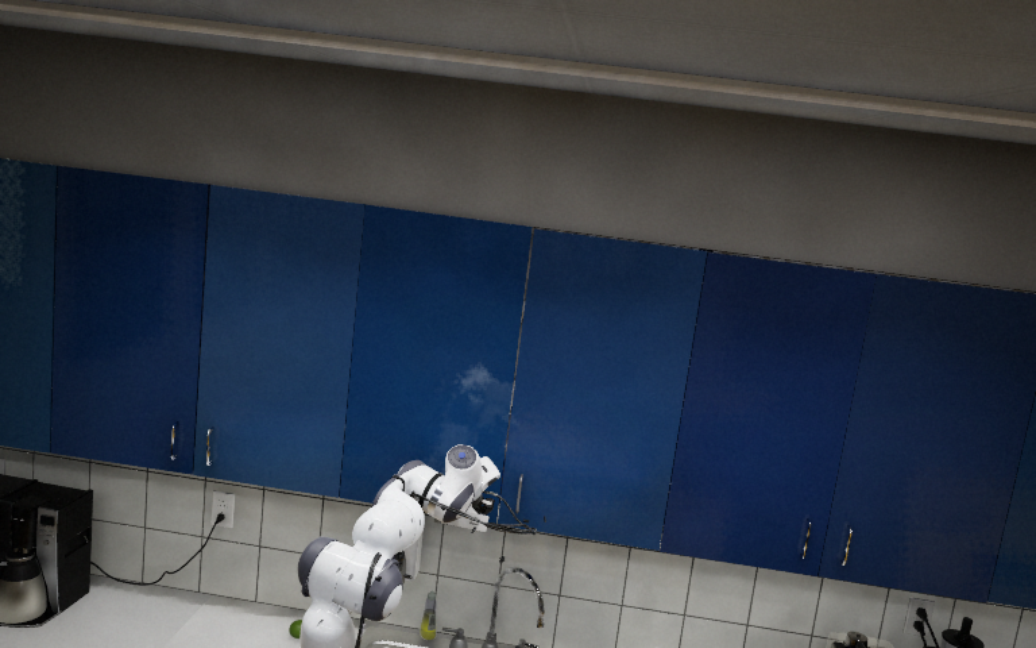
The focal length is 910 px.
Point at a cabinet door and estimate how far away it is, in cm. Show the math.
Position in the image: (611, 469)
Edge pixels: (582, 538), (620, 240)
Size in the image = √((620 − 582)² + (538 − 240)²) = 300 px
Real size ≈ 82.9 cm
Distance = focal length × real size / size in the image = 910 × 82.9 / 300 = 251.5 cm
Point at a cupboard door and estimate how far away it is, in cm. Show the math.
Position in the image: (109, 386)
Edge pixels: (117, 462), (134, 175)
Size in the image = √((134 − 117)² + (462 − 175)²) = 288 px
Real size ≈ 82.8 cm
Distance = focal length × real size / size in the image = 910 × 82.8 / 288 = 261.6 cm
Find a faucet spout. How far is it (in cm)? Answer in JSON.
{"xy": [494, 614], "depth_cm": 289.1}
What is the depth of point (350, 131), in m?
2.414
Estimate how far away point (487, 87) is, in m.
2.356
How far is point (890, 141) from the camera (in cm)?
227.4
